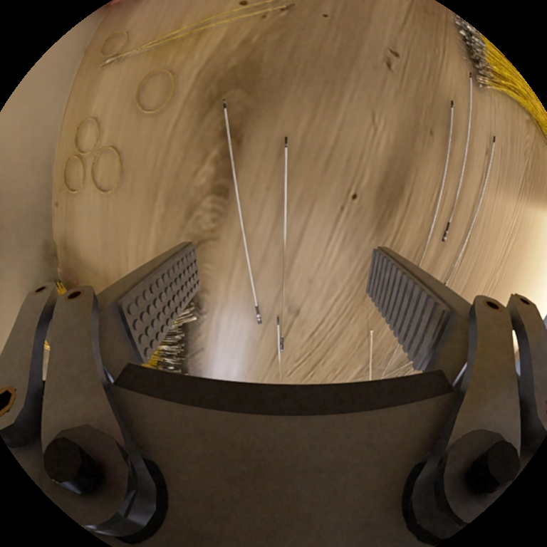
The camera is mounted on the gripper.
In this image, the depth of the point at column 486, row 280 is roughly 4.7 inches.
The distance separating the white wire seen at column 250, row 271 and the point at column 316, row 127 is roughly 3.4 inches.
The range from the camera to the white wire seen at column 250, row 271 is 4.9 inches.
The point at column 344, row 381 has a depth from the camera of 6.4 inches.
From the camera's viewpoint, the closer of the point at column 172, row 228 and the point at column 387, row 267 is the point at column 387, row 267.
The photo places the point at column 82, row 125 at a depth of 3.4 inches.
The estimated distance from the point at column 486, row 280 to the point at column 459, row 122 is 5.0 inches.
